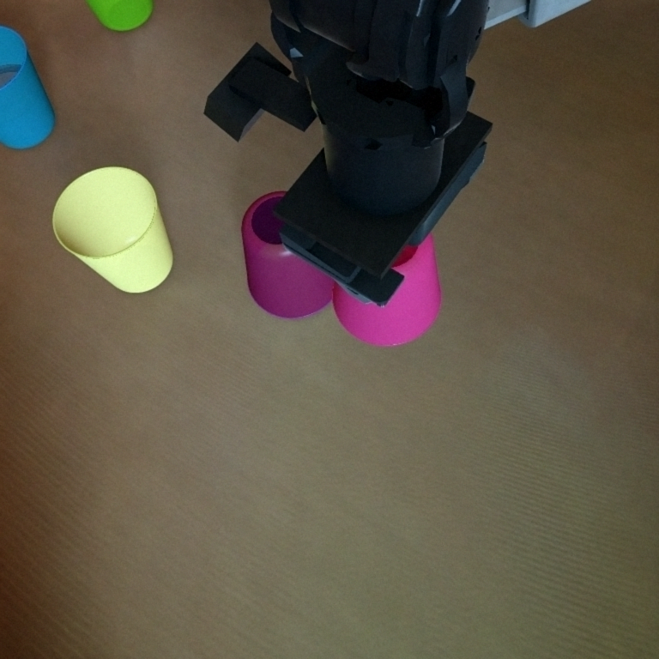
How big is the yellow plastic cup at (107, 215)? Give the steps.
Real span: about 9.7 cm
Edges: (68, 185), (172, 264)
Apparent span = sqrt((172 - 68)^2 + (264 - 185)^2) = 131 px
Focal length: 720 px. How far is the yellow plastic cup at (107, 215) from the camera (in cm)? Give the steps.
Depth = focal length * real span / apparent span = 720 * 9.7 / 131 = 53.3 cm
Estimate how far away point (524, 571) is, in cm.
48.0
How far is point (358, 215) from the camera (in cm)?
35.3
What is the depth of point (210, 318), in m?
0.57
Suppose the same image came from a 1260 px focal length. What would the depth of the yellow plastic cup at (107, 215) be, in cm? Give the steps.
Depth = focal length * real span / apparent span = 1260 * 9.7 / 131 = 93.3 cm
